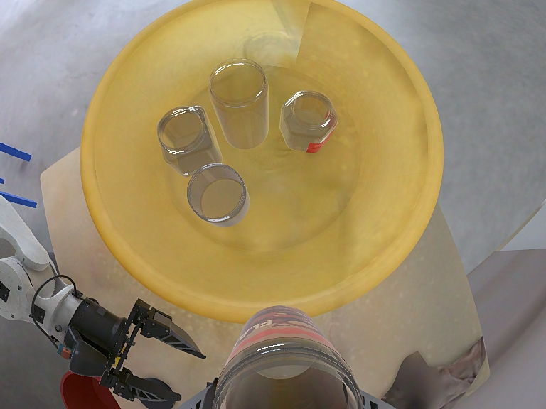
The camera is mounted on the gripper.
### Between the grey cloth seen at (430, 390) and the square jar seen at (175, 138), what's the distance?
Options: 293 mm | 633 mm | 430 mm
633 mm

### Tell me the distance from the viewpoint to the grey cloth seen at (430, 390).
Options: 348 mm | 742 mm | 163 mm
348 mm

### Where along the depth axis is the spot at (183, 334), counting from the camera?
Options: 142 mm | 1294 mm | 620 mm | 297 mm
297 mm

